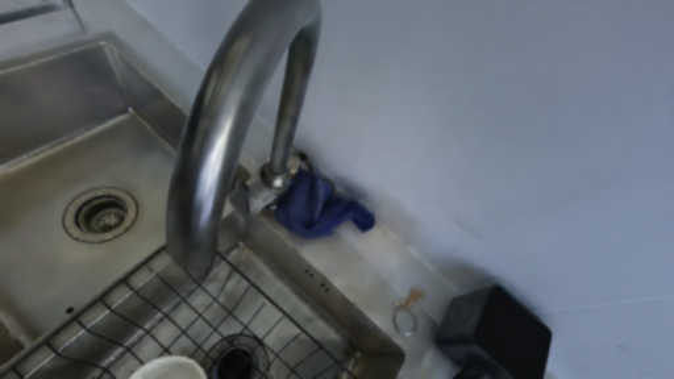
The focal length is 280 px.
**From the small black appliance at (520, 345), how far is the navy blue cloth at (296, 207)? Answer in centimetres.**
34.7

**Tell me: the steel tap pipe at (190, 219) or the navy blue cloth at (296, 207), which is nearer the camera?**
steel tap pipe

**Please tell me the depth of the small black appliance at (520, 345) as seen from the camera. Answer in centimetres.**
36.6

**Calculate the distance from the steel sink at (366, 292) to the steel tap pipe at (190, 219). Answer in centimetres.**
36.8

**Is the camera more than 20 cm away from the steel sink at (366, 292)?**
yes

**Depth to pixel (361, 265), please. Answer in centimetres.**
45.5

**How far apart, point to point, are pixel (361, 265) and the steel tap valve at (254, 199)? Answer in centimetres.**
19.9

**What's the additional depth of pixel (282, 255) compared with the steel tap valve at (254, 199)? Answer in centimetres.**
10.6

